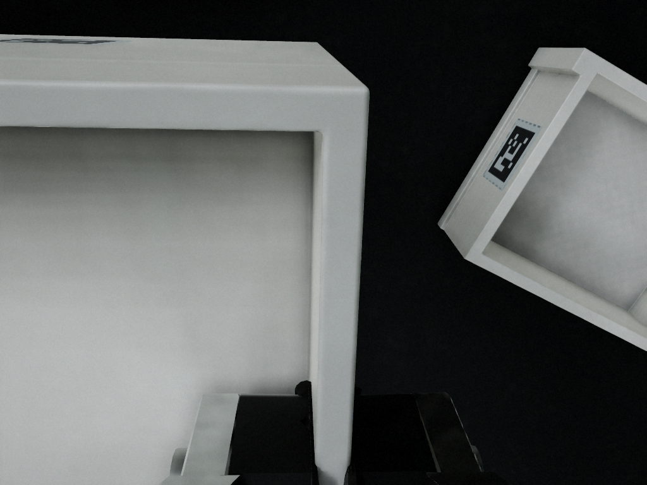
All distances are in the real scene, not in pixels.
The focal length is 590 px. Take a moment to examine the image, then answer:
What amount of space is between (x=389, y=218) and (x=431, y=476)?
0.196m

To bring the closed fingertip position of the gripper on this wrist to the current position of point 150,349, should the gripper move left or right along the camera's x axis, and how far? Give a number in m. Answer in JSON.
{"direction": "left", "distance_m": 0.025}

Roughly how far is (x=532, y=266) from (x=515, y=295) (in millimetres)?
25

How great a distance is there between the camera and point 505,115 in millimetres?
240

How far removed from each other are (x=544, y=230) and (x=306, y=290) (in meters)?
0.199

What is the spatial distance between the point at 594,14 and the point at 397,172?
0.098 meters

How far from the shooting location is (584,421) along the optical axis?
293 millimetres

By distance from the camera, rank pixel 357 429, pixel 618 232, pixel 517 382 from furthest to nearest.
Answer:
pixel 517 382 > pixel 618 232 > pixel 357 429

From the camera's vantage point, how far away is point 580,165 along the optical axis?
0.247 m

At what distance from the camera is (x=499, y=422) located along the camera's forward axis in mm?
291

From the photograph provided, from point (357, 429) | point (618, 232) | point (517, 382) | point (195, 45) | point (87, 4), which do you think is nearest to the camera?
point (357, 429)

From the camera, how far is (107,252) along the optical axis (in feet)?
0.263

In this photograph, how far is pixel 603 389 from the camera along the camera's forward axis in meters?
0.287

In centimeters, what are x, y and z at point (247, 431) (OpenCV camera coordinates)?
(-0.9, 2.2, 7.0)

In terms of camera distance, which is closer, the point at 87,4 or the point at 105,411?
the point at 105,411

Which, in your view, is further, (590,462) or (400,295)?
(590,462)

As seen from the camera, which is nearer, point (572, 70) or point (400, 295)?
point (572, 70)

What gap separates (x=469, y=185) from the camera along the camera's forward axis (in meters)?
0.245

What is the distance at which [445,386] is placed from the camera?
11.17 inches

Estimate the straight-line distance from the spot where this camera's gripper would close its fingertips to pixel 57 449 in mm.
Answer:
42

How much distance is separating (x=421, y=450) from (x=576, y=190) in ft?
0.695

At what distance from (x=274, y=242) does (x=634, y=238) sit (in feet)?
0.746

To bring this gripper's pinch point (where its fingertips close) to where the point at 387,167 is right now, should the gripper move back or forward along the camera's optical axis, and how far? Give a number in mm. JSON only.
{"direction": "forward", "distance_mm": 165}

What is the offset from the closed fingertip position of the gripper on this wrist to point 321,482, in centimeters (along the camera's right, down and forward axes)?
(0.0, 0.0, -1.8)

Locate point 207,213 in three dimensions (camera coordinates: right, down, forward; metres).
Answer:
(-0.016, -0.004, 0.079)

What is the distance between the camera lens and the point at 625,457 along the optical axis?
30.0 centimetres

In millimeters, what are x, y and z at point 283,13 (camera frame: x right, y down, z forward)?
(-16, -89, 228)
